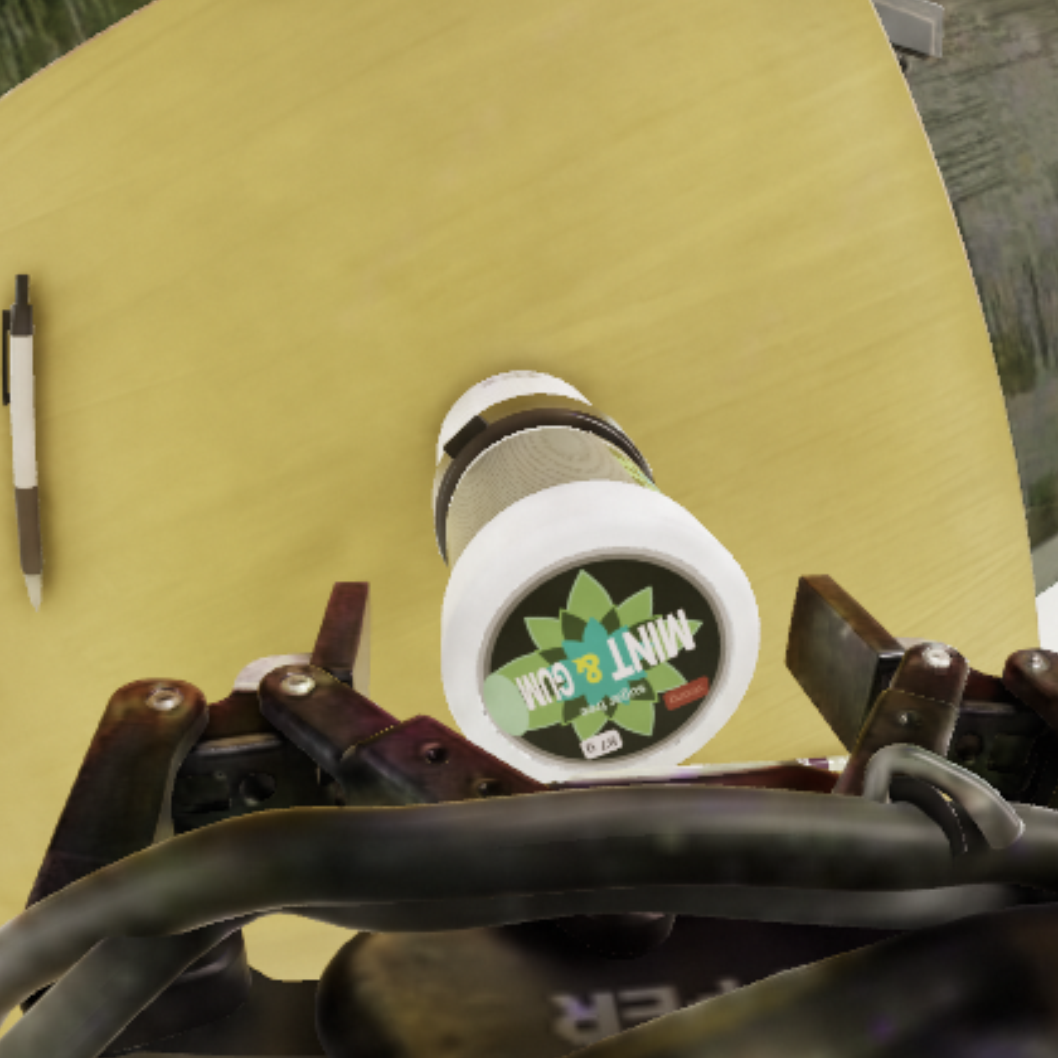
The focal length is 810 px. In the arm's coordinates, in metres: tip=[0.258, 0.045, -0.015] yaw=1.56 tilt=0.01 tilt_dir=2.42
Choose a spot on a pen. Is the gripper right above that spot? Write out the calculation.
Pen: at (28, 563)
Going straight down, the gripper lands at: (550, 520)
Error right in the image ≈ -0.199 m
Error up in the image ≈ -0.051 m
Image right, in the arm's axes = (cos(yaw), sin(yaw)) = (cos(1.56), sin(1.56)) = (0.011, 1.000)
Image up, in the arm's axes = (-sin(yaw), cos(yaw)) = (-1.000, 0.011)
Move = error right × image right + error up × image up = -0.199 × (0.011, 1.000) + (-0.051) × (-1.000, 0.011) = (0.049, -0.200) m
Target = tip + move = (0.258, 0.045) + (0.049, -0.200) = (0.307, -0.155) m
Length of the move = √(0.049² + (-0.200)²) = 0.206 m
Lined up (within 0.02 m)? 0.206 ≥ 0.02, so no
